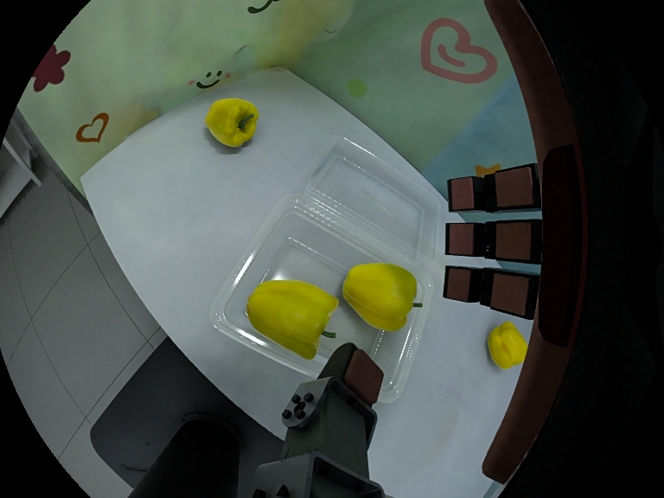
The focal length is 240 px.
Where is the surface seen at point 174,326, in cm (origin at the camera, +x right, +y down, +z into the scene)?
(-18.3, 9.0, 22.5)

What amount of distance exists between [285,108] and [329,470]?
1.618 feet

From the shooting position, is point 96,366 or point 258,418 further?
point 96,366

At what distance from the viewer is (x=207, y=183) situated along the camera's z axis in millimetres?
298

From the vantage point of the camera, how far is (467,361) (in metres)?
0.331

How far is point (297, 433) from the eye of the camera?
0.069 m

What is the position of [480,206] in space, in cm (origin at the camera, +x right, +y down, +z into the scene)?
(11.0, -3.2, 15.2)

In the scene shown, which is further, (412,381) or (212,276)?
(412,381)

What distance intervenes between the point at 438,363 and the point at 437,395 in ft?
0.172

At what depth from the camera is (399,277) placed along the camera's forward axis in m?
0.251

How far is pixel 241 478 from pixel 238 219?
666mm

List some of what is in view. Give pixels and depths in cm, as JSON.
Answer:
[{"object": "yellow pepper", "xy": [289, 303], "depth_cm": 21.3}]

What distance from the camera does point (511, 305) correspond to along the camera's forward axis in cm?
12.0

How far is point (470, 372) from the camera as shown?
0.326m

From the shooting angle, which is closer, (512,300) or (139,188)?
(512,300)

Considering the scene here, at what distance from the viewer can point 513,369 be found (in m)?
0.361

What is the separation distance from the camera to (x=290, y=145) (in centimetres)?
36.8

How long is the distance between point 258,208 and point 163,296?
6.67 inches
